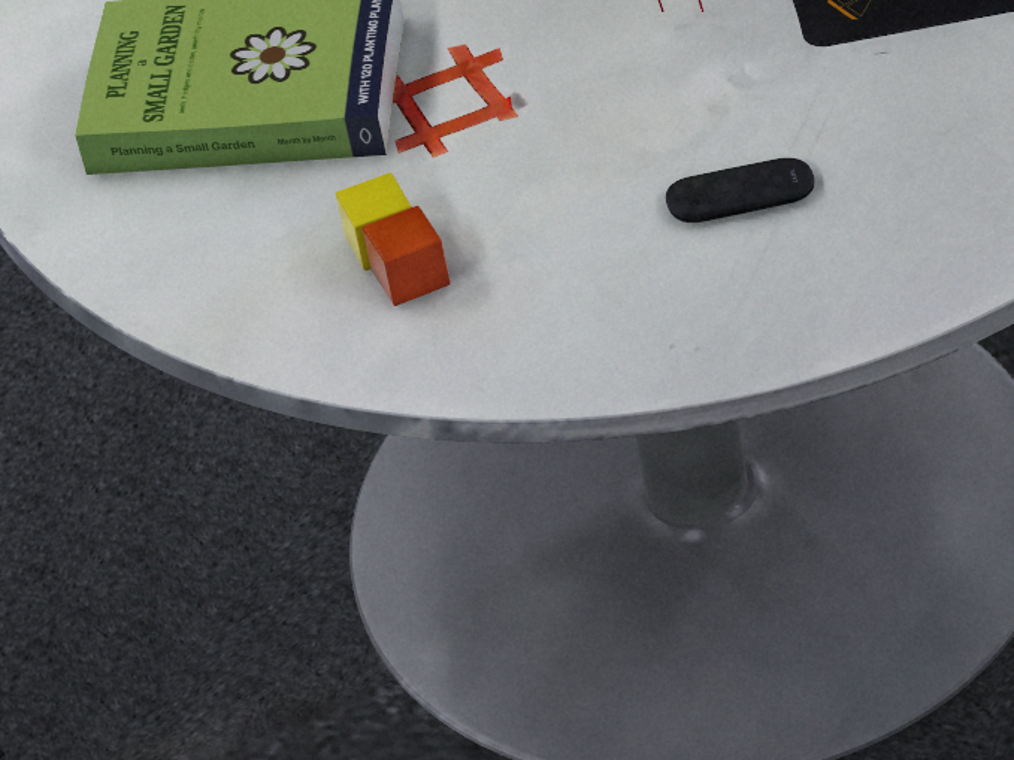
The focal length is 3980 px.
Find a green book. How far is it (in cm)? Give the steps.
Location: (245, 81)
Endpoints: (85, 87), (397, 66)
Size in the image = √((397 − 85)² + (87 − 66)²) = 313 px
True size ≈ 26.3 cm
Distance = focal length × true size / size in the image = 3980 × 26.3 / 313 = 334.4 cm
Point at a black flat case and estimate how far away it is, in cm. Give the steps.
Location: (795, 184)
Endpoints: (667, 204), (813, 175)
Size in the image = √((813 − 667)² + (204 − 175)²) = 149 px
True size ≈ 11.9 cm
Distance = focal length × true size / size in the image = 3980 × 11.9 / 149 = 317.9 cm
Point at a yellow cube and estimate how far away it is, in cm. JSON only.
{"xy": [357, 209], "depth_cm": 317.4}
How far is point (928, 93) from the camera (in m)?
3.253
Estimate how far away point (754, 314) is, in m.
3.086
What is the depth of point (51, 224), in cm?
329.6
